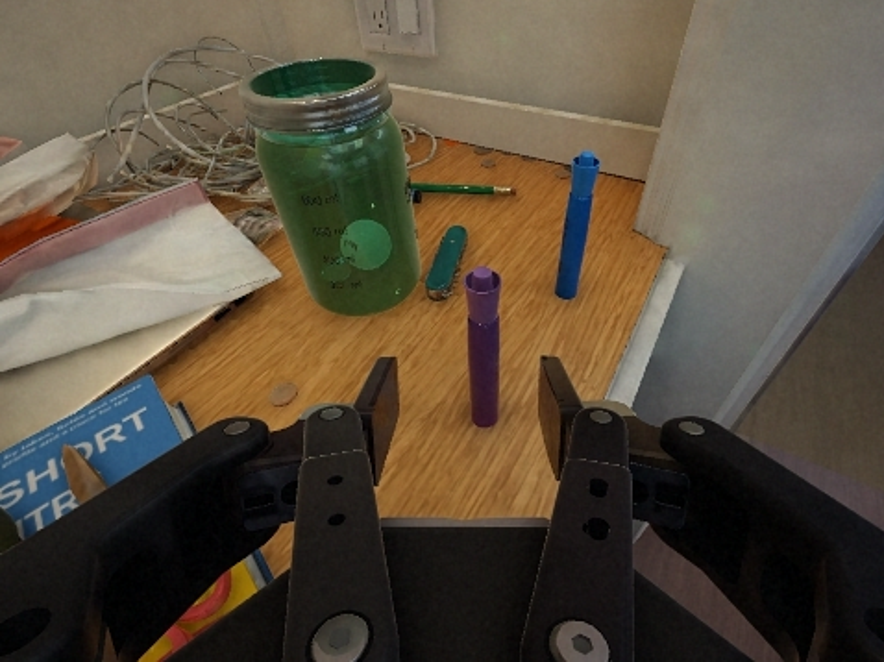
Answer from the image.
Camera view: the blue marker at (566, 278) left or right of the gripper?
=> That's right.
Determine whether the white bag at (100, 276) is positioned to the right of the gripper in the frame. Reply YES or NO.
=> NO
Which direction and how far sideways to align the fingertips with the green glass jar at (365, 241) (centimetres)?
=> For the green glass jar at (365, 241): 7.1 cm to the left.
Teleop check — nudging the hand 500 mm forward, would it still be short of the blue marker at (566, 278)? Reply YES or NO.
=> NO
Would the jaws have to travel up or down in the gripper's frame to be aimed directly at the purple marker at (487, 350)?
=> In the end effector's frame, pointing straight at the purple marker at (487, 350) requires the gripper to move down.
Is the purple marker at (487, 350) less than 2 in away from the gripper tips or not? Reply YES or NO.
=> NO
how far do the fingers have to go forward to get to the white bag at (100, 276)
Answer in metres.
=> Something like 0.177 m.
